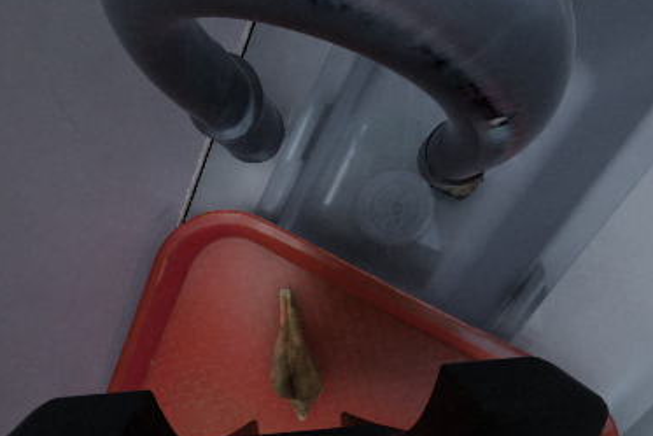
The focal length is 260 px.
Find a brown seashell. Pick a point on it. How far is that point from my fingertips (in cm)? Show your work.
Where the fingertips would meet: at (299, 423), depth ≈ 14.1 cm
Brown seashell: at (303, 373), depth ≈ 16.0 cm
Ahead = object depth - fingertip depth = 16.0 - 14.1 = 1.9 cm
Right of the fingertips ≈ 0.3 cm
Down from the fingertips ≈ -1.8 cm
Straight-line distance = sqrt(ahead^2 + right^2 + down^2) = sqrt(1.9^2 + 0.3^2 + (-1.8)^2) = 2.6 cm
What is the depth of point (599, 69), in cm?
16.9
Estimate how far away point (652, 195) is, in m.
0.14
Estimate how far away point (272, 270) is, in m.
0.18
